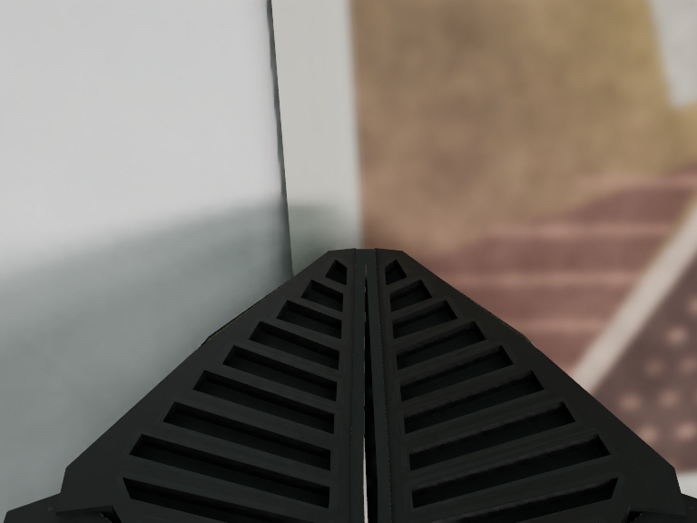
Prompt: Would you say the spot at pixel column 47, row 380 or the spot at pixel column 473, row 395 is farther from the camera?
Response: the spot at pixel column 47, row 380

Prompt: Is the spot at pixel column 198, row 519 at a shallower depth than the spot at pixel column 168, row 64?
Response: yes

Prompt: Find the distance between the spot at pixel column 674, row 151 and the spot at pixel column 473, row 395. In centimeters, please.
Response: ~6.4 cm

